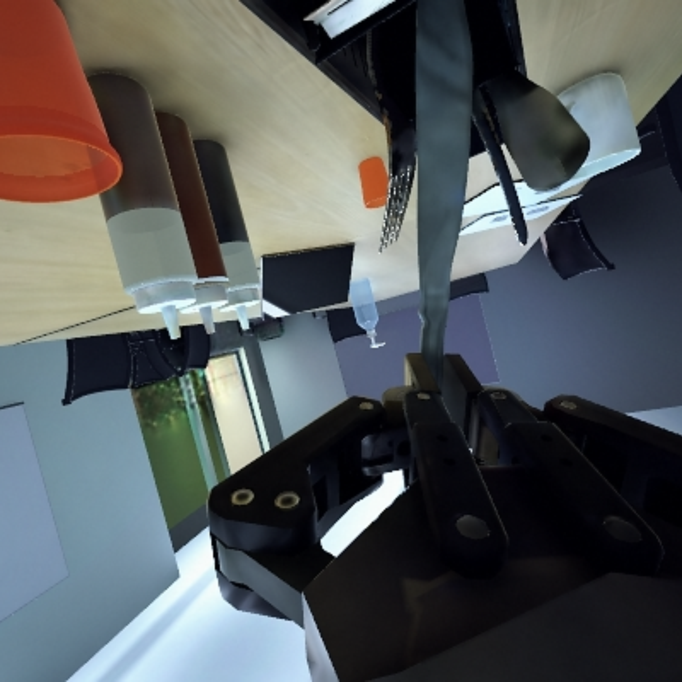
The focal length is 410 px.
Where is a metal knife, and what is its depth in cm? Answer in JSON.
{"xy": [452, 120], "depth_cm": 14.8}
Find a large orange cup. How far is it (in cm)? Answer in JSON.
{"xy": [12, 89], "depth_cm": 17.8}
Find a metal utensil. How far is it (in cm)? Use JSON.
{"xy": [544, 133], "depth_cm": 14.4}
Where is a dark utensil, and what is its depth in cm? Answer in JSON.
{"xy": [396, 123], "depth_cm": 18.6}
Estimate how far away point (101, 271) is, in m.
0.694
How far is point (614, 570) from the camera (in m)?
0.066
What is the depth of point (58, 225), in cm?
47.3
